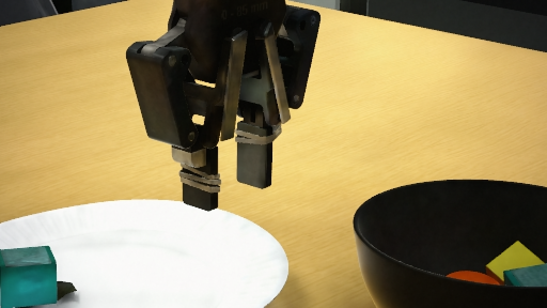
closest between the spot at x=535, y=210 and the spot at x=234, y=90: the spot at x=234, y=90
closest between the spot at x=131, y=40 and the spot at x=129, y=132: the spot at x=129, y=132
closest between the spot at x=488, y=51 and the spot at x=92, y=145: the spot at x=92, y=145
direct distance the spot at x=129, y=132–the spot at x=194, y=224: 267 millimeters
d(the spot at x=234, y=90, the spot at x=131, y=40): 748 millimeters
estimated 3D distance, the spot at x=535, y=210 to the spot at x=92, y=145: 413 millimeters
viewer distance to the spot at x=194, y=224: 947 millimeters
